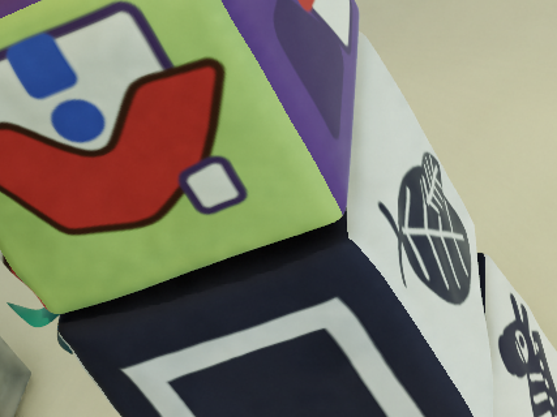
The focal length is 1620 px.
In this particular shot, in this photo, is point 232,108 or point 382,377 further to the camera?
point 382,377

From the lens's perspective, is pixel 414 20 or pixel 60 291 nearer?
pixel 60 291

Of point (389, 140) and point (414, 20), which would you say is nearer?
point (389, 140)

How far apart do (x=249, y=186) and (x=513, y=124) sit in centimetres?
28.5

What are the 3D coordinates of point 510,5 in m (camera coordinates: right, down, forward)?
(0.094, -0.082, 0.657)

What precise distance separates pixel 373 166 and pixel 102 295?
0.227ft

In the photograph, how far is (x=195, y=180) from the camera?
13.20 inches

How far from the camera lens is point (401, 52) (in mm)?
669

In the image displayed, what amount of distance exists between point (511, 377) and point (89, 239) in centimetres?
13.4

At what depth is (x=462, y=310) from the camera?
402 millimetres

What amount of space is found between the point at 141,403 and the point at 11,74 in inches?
3.85

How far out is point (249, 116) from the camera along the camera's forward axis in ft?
1.062

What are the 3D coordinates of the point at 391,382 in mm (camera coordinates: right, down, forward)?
(26, 41, 377)

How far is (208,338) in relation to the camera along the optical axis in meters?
0.367

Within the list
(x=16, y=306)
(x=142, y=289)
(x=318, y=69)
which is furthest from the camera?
(x=16, y=306)

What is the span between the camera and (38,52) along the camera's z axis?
316 millimetres

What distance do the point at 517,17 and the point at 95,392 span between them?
0.224 m

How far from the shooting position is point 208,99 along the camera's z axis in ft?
1.051

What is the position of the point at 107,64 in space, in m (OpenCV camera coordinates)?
(-0.033, -0.028, 0.316)

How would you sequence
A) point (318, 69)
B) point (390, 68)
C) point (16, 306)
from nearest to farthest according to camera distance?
point (318, 69) → point (16, 306) → point (390, 68)

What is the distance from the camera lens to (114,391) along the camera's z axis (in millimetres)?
381

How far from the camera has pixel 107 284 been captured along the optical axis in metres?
0.360

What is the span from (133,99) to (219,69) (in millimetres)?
19
